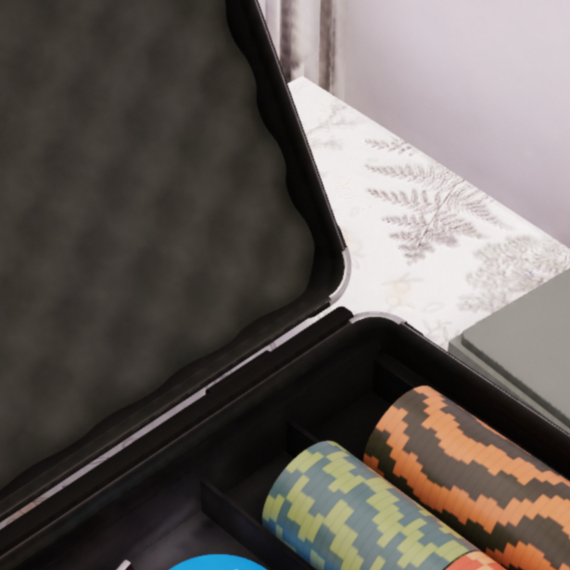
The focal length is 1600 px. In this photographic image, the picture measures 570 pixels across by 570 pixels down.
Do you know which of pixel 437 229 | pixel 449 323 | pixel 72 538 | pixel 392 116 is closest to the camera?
pixel 72 538

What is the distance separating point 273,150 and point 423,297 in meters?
0.108

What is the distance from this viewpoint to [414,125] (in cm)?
80.3

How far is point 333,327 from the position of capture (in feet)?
1.957

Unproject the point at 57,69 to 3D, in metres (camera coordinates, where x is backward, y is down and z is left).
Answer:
(-0.545, -0.073, 0.077)

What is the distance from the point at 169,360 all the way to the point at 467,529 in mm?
126

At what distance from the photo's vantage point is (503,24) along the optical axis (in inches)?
28.42

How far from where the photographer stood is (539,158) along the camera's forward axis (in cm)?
74.3

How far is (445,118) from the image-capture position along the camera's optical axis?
2.567 feet

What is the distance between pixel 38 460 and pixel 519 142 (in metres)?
0.305

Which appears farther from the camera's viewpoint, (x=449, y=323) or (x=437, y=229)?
(x=437, y=229)

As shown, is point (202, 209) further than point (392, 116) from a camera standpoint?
No

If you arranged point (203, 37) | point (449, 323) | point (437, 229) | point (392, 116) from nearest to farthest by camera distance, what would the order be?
point (203, 37), point (449, 323), point (437, 229), point (392, 116)

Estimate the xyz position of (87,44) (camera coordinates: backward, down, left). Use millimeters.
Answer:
(-551, -82, 67)

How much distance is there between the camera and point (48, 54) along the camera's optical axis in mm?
543

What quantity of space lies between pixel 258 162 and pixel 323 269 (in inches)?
1.94

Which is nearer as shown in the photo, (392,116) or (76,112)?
(76,112)

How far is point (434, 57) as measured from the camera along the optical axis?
768mm

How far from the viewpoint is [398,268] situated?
0.685 metres

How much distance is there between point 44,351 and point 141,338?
42 mm

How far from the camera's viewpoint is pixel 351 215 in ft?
2.334

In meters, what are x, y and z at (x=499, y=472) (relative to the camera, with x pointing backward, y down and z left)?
(-0.538, 0.063, -0.072)

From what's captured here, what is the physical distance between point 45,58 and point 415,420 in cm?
17.7
